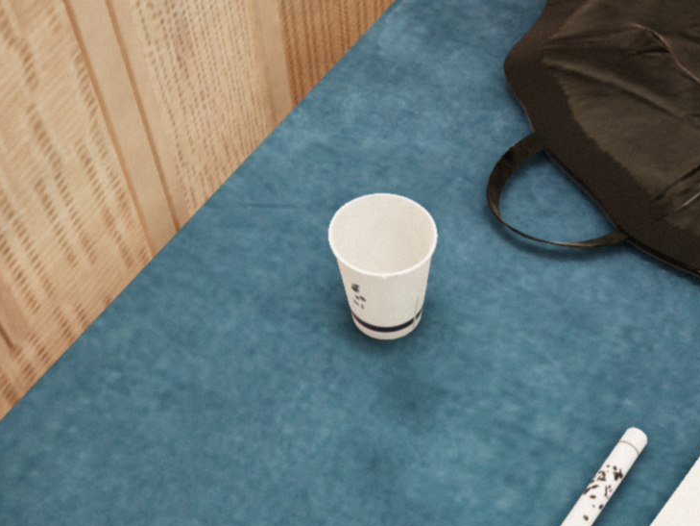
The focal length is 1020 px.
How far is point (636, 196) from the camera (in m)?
0.800
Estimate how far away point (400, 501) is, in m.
0.683
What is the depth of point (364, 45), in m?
0.930
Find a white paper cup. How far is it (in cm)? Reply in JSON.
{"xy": [379, 243], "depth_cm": 74.8}
